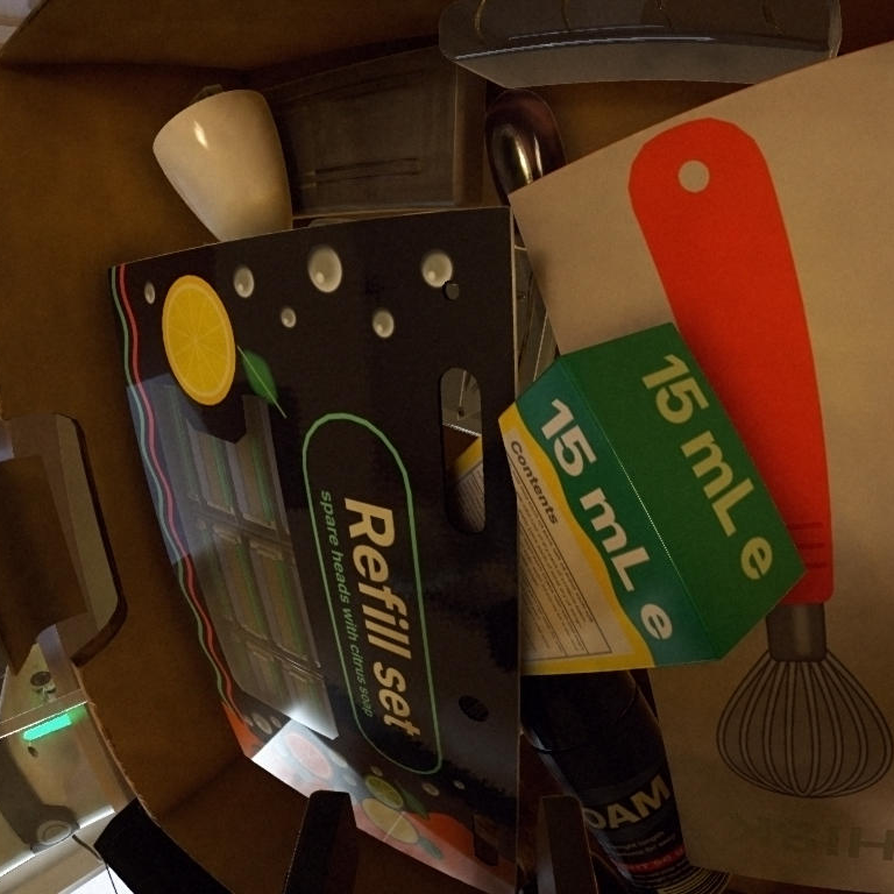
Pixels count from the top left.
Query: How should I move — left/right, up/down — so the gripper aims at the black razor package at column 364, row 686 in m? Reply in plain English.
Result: Go 0.022 m to the left and 0.002 m up.
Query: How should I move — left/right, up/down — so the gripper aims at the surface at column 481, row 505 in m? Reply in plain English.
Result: Go 0.007 m to the right and 0.060 m up.
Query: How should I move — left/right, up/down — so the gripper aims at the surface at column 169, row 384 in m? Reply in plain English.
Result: Go 0.075 m to the left and 0.076 m up.
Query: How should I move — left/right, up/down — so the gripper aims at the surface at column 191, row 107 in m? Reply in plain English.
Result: Go 0.069 m to the left and 0.152 m up.
